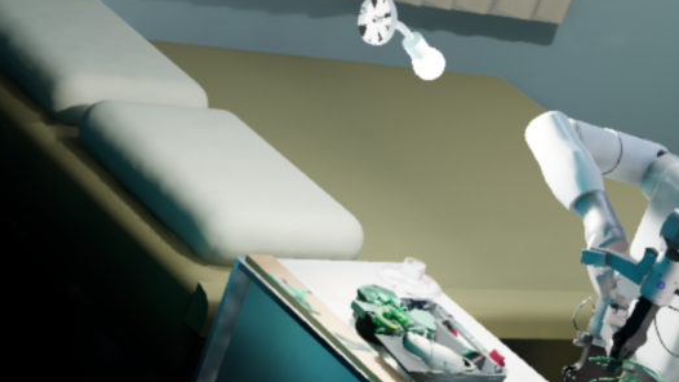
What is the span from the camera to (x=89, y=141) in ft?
16.781

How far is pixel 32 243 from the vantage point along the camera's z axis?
17.155ft

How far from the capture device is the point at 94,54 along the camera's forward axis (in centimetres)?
539.2

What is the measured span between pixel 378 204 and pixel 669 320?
3.951 feet

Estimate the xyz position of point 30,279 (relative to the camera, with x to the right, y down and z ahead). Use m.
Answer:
(-0.676, 0.193, 5.194)

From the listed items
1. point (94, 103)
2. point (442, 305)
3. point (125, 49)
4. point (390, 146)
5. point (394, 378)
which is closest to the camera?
point (394, 378)

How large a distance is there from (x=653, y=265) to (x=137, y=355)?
52.86 inches

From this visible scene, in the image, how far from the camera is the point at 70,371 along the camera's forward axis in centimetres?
505.8

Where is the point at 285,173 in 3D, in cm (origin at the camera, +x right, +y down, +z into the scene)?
(-11.5, -3.7, 510.5)

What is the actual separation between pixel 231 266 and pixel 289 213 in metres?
0.167

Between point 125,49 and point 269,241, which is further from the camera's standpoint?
point 125,49

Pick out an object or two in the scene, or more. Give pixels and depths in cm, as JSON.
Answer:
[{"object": "brown board", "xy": [377, 369], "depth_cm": 433.3}, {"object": "white lamp holder", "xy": [393, 274], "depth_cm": 480.2}]

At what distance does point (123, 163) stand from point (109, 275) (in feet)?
0.792

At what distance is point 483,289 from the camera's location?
17.123 feet

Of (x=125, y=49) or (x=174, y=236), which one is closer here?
(x=174, y=236)

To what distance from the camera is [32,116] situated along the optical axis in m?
5.265

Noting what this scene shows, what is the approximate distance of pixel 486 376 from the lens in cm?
441.1

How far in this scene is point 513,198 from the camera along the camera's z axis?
5868 mm
